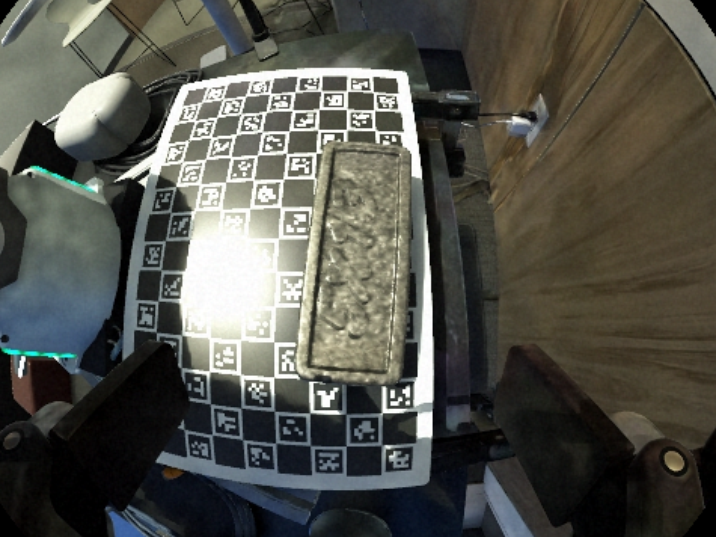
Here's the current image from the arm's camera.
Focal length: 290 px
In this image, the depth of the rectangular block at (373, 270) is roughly fourteen centimetres.
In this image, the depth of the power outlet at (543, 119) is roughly fifty-four centimetres.
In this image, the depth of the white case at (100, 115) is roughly twenty-one centimetres.
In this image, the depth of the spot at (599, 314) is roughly thirty-nine centimetres.
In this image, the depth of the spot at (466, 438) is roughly seventeen centimetres.
